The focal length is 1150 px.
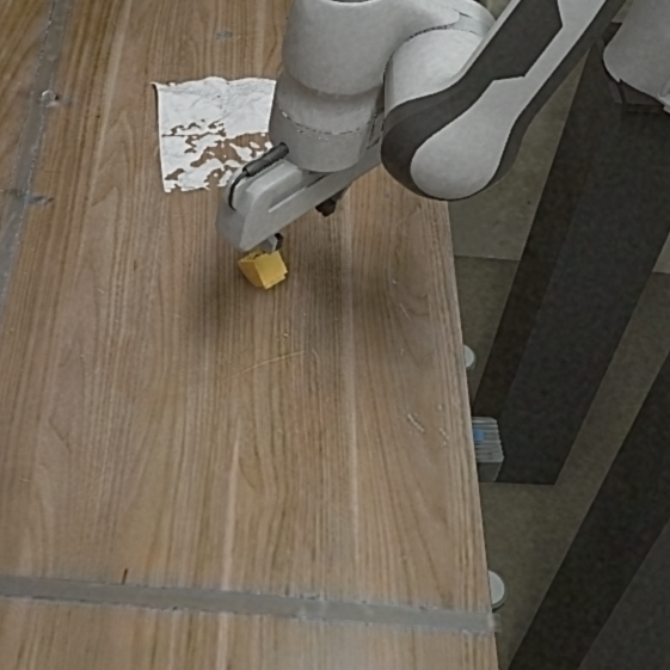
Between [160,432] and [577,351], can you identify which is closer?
[160,432]

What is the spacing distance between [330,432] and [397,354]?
0.118 meters

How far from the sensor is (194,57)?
140.1 cm

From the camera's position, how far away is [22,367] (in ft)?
3.534

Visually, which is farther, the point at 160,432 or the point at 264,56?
the point at 264,56

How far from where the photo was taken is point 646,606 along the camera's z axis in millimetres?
1374

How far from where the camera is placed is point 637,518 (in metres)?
1.315

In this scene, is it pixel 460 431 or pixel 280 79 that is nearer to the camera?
pixel 280 79

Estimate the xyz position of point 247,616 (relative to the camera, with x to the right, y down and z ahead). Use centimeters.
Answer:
(-7.1, 22.6, 94.9)

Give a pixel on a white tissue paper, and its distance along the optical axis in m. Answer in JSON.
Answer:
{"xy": [186, 98], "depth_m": 1.335}

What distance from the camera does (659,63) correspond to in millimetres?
1402

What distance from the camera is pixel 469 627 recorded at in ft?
3.171

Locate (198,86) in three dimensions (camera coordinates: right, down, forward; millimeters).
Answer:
(-164, -299, 1363)

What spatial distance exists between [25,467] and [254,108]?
53.5cm

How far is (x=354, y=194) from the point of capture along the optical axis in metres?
1.276

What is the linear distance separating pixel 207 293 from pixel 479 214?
1283mm

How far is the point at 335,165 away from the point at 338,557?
0.330m

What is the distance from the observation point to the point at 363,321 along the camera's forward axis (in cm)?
116.0
